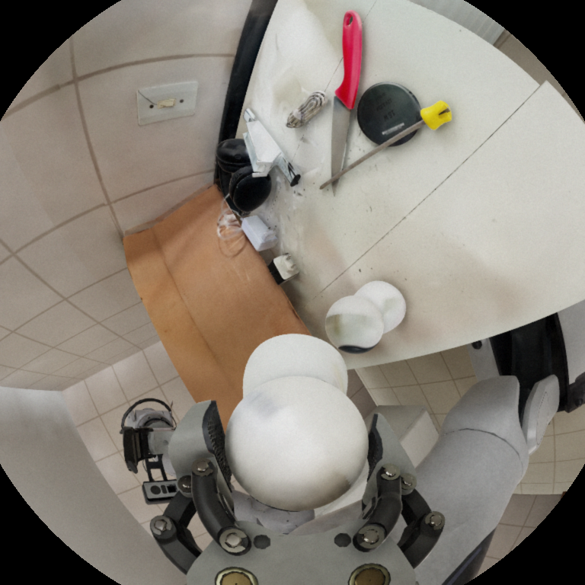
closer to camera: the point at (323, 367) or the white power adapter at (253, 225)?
point at (323, 367)
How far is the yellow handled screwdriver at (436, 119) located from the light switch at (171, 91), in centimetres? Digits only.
45.6
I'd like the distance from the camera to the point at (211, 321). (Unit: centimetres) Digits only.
53.3
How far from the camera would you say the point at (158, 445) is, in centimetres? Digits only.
25.8
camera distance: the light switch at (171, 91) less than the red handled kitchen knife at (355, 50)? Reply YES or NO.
NO.
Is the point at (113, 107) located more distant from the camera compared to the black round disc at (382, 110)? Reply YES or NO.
YES.
